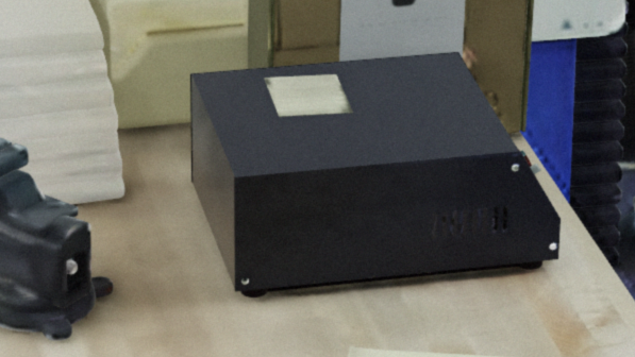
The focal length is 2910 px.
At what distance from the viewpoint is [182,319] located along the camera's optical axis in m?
2.99

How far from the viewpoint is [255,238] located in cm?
298.4

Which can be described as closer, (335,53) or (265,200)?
(265,200)

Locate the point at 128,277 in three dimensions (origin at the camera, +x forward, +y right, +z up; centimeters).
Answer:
(306.4, -19.8, -10.4)

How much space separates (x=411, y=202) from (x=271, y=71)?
263 mm

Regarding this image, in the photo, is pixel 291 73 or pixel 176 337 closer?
pixel 176 337

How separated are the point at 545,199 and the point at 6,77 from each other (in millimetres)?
624

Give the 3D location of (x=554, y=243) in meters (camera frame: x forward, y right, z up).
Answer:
(3.063, 0.250, -0.069)

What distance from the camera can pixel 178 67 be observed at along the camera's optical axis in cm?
334.8

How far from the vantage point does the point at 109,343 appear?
2942 millimetres

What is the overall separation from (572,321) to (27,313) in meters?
0.56

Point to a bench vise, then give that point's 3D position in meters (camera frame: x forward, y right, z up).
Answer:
(57, 268), at (2.935, -0.260, -0.090)

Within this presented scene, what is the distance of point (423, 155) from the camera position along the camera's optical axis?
299.5 centimetres

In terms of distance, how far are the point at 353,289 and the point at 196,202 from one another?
0.26 meters

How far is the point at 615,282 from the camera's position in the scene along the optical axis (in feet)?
10.05

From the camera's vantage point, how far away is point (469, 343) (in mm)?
2947

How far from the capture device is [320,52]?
325.7 cm

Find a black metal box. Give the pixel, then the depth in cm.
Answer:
(437, 187), 300.3 cm
